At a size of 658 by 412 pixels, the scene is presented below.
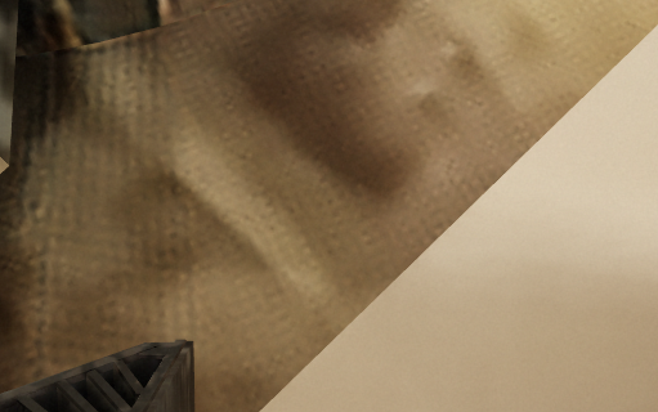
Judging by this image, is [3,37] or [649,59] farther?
[3,37]

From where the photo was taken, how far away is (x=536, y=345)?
0.07 m

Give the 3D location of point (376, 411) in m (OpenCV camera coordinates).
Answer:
(0.004, 0.017, 0.067)

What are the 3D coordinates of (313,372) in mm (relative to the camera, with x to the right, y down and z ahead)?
(-1, 14, 68)

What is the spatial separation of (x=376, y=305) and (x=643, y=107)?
0.03 metres

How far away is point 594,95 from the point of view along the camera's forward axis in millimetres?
77

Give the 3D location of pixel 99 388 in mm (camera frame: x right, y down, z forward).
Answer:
(-19, 15, 65)

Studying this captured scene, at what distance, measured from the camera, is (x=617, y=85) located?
0.08 m

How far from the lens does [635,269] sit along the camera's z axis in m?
0.07

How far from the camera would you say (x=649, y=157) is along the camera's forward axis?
0.07 meters

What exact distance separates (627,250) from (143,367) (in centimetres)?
4.5

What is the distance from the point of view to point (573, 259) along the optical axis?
0.07 meters

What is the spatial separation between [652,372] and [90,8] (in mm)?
137

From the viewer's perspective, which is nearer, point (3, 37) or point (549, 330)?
point (549, 330)

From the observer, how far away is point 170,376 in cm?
6.8

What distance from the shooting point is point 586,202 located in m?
0.07

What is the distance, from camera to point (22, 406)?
6.2 centimetres
